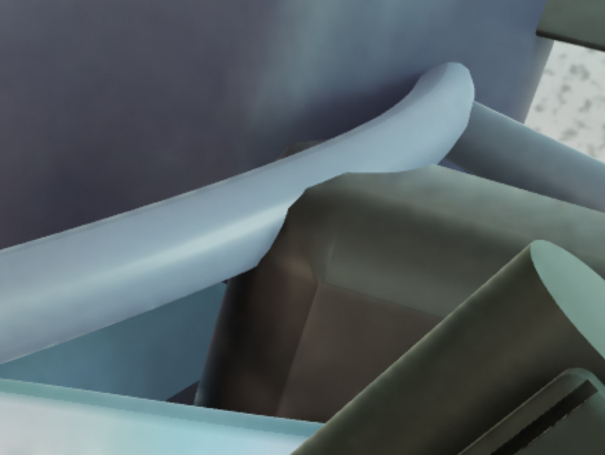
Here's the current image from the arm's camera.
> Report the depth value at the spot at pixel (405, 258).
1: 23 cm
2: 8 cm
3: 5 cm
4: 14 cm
1
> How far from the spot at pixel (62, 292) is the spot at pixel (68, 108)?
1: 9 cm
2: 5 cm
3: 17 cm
3
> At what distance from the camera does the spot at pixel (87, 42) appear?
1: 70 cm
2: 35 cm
2
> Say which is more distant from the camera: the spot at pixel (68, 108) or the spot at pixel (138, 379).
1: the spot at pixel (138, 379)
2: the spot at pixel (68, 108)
2
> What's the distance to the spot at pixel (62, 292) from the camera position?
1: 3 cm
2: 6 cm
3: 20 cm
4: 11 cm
3
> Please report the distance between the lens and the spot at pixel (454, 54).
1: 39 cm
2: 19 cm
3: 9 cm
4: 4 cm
1
